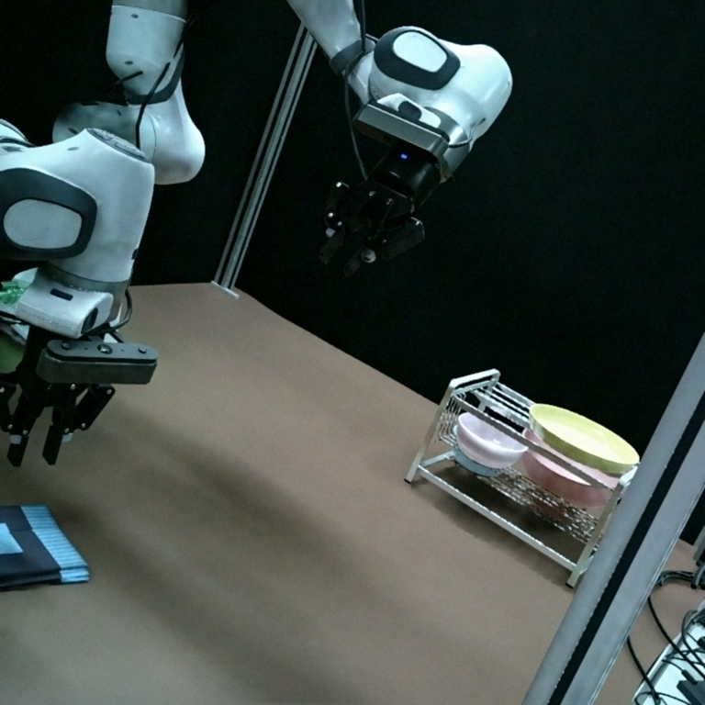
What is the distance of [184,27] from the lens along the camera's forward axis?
1.516 m

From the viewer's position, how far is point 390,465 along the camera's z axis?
168.8 cm

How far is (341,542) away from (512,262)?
78.5 cm

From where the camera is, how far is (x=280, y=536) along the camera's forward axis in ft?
4.410

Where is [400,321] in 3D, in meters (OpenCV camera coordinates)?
(0.099, -0.063, 2.072)

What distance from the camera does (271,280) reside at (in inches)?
87.61

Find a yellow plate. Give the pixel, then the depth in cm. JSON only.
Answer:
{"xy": [570, 441], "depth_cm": 158.9}

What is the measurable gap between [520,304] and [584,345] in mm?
148

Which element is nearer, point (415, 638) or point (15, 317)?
point (15, 317)

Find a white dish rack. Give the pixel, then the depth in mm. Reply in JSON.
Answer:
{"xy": [480, 415], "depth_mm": 1573}

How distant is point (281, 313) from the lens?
2.209 m

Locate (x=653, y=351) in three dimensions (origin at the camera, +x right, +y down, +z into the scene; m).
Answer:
(0.550, -0.003, 1.849)

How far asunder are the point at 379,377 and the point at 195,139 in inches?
27.32

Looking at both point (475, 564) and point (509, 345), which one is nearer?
point (475, 564)

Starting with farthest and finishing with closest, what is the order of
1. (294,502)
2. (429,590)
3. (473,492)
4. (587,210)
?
(587,210), (473,492), (294,502), (429,590)

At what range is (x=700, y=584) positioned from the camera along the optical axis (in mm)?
1688

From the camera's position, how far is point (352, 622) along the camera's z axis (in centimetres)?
122.0

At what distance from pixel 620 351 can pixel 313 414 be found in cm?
58.6

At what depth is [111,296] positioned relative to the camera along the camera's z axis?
999 mm
